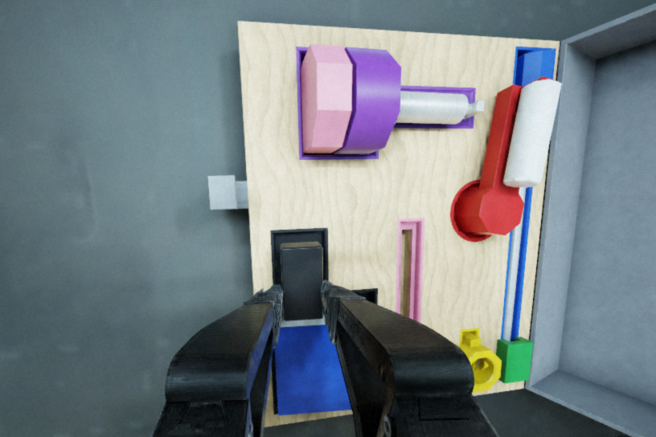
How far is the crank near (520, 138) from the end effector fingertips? 0.129 meters.
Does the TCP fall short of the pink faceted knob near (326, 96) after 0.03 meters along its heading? No.
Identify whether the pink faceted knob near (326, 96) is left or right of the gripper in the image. Right.
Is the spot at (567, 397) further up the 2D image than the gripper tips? No.
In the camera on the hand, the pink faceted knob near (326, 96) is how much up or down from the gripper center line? Up by 0.086 meters.
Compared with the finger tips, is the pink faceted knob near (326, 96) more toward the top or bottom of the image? Top.
